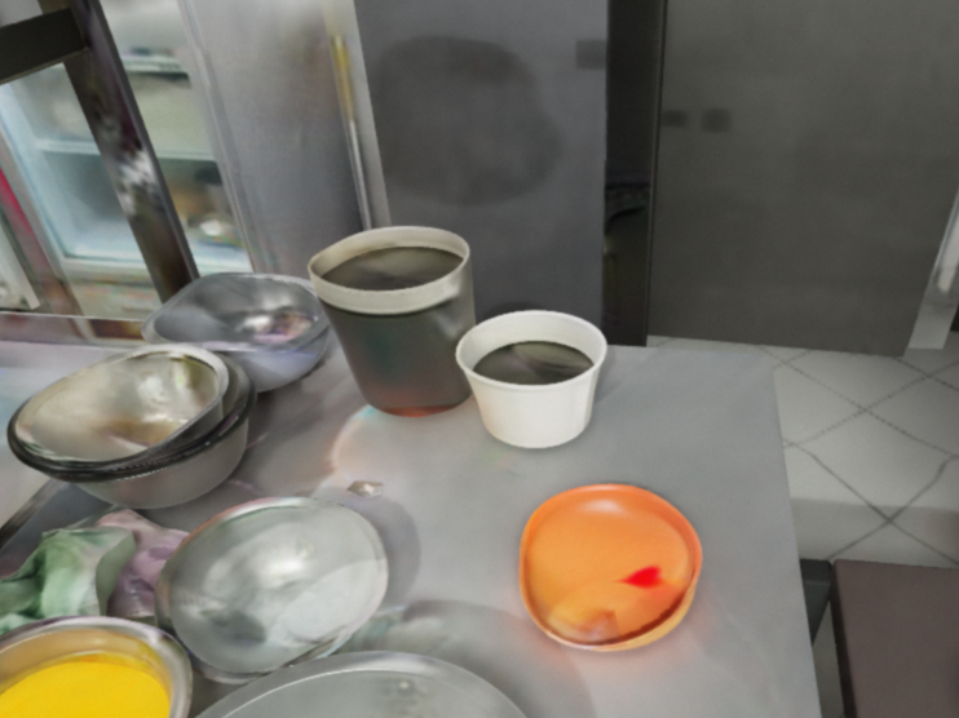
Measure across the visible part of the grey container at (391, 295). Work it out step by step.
True size ≈ 19.6 cm
Opposite edges: (386, 227), (401, 416)
Apparent size = √((401 − 386)² + (416 − 227)²) = 190 px
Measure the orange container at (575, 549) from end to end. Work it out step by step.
True size ≈ 14.2 cm
Opposite edges: (519, 567), (701, 567)
Apparent size = 701 − 519 = 182 px
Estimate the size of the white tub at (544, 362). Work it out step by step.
True size ≈ 12.0 cm
Opposite edges: (468, 379), (597, 379)
Apparent size = 597 − 468 = 129 px
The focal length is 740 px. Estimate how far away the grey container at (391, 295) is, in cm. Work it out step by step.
Depth = focal length × true size ÷ apparent size = 740 × 19.6 ÷ 190 = 76.3 cm
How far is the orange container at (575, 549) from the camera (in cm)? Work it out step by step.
Depth = focal length × true size ÷ apparent size = 740 × 14.2 ÷ 182 = 57.7 cm
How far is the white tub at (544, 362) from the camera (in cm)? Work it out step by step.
Depth = focal length × true size ÷ apparent size = 740 × 12.0 ÷ 129 = 68.8 cm
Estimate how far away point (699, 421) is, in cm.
75.8
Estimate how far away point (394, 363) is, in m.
0.699
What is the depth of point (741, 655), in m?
0.544
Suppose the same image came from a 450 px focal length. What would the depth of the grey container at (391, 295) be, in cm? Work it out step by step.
Depth = focal length × true size ÷ apparent size = 450 × 19.6 ÷ 190 = 46.4 cm
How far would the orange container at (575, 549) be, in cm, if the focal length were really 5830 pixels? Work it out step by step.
Depth = focal length × true size ÷ apparent size = 5830 × 14.2 ÷ 182 = 454.9 cm
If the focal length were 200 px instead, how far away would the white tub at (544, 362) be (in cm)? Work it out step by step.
Depth = focal length × true size ÷ apparent size = 200 × 12.0 ÷ 129 = 18.6 cm
